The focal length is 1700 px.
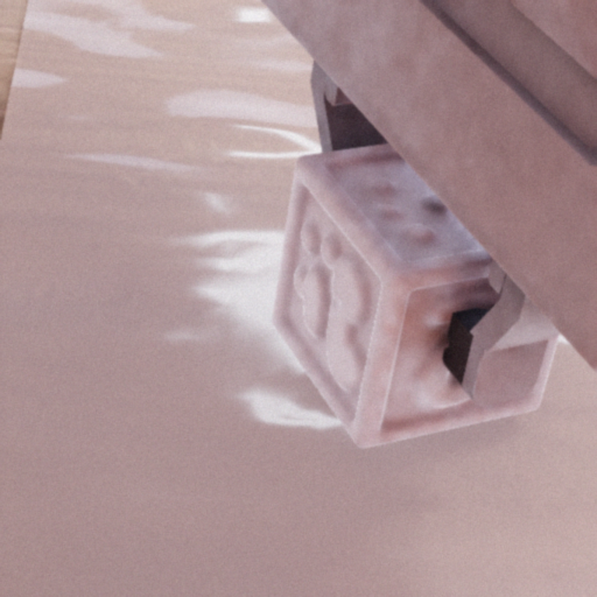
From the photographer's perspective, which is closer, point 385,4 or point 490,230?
point 490,230

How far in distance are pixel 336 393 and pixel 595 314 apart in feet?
0.343

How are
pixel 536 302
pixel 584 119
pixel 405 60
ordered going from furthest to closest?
1. pixel 405 60
2. pixel 536 302
3. pixel 584 119

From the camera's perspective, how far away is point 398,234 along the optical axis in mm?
393

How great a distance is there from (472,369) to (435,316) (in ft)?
0.049

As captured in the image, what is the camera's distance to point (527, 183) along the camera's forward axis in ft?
1.108

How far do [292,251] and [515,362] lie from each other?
67 mm

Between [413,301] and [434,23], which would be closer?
[434,23]

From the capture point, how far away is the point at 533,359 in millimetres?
391

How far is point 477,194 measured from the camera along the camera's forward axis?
0.355m

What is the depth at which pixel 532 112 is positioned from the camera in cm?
33.3

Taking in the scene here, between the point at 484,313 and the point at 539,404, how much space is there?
44mm

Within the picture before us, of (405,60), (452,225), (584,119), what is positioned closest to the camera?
(584,119)

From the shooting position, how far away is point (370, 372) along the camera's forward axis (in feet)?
1.293

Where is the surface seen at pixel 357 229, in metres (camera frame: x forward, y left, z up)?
(0.390, -0.013, 0.016)

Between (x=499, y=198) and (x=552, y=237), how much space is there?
1.9cm

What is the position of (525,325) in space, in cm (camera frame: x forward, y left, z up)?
(37.0, -4.9, -0.6)

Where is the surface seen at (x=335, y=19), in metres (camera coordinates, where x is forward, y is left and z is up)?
(0.399, -0.009, 0.065)

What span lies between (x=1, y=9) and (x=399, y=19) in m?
0.239

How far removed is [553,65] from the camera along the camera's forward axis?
1.076 feet

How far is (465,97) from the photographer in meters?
0.354

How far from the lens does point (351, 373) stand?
1.324ft

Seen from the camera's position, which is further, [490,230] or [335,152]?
[335,152]
